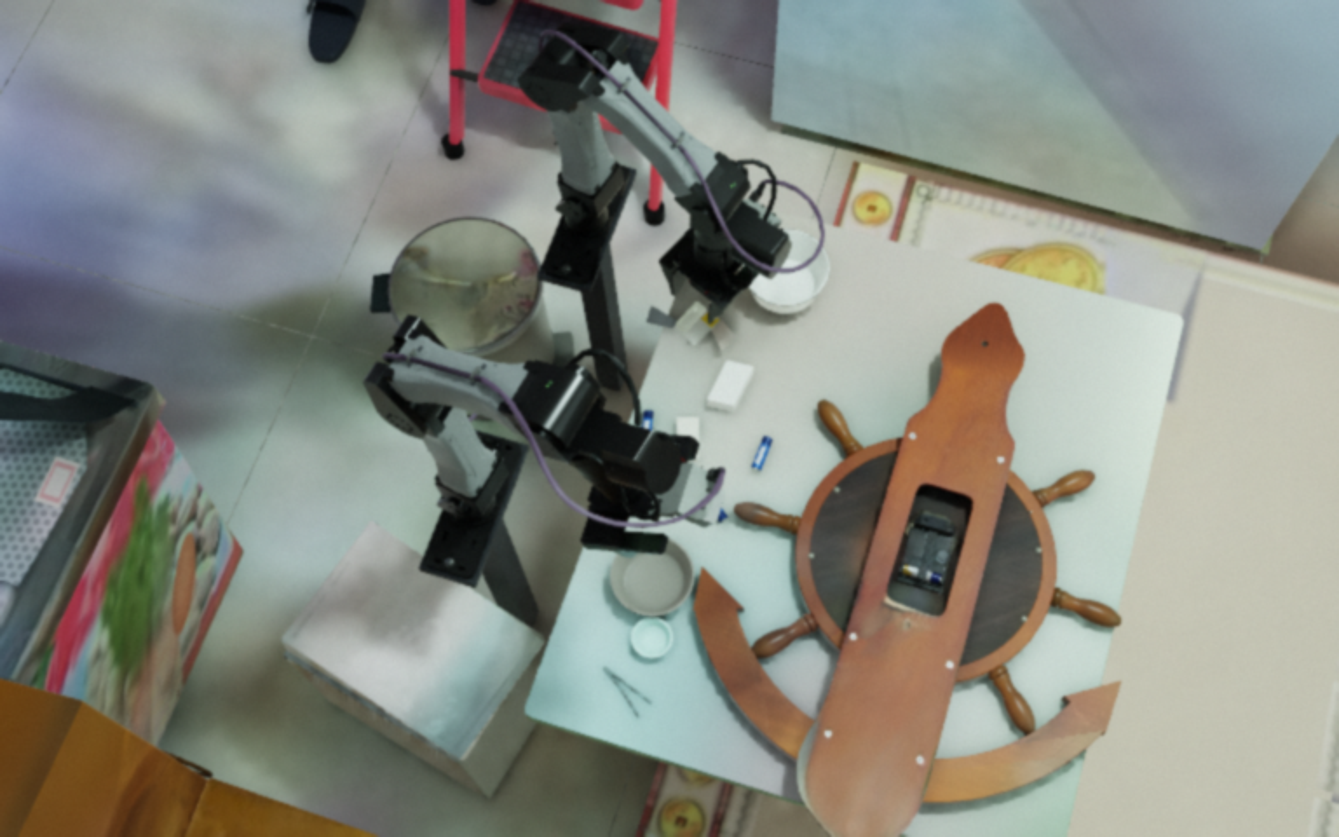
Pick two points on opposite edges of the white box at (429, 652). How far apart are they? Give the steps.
Actual size ~ 32.5 cm
Edge pixels: (324, 581), (502, 702)
Apparent size = sqrt((502 - 324)**2 + (702 - 581)**2) = 215 px
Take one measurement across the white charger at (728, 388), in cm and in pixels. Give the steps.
Actual size ~ 7.0 cm
Edge pixels: (718, 409), (740, 364)
Apparent size = sqrt((740 - 718)**2 + (409 - 364)**2) = 50 px
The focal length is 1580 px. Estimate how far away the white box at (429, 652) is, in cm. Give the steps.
Depth = focal length * actual size / apparent size = 1580 * 32.5 / 215 = 238.8 cm
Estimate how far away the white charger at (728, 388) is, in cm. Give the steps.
Depth = focal length * actual size / apparent size = 1580 * 7.0 / 50 = 221.2 cm
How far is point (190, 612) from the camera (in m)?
2.482
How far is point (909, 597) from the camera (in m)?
2.035
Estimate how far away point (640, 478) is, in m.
1.577
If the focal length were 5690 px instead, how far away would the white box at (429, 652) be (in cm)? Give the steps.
Depth = focal length * actual size / apparent size = 5690 * 32.5 / 215 = 860.1 cm
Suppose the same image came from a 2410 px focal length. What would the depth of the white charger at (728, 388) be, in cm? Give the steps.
Depth = focal length * actual size / apparent size = 2410 * 7.0 / 50 = 337.4 cm
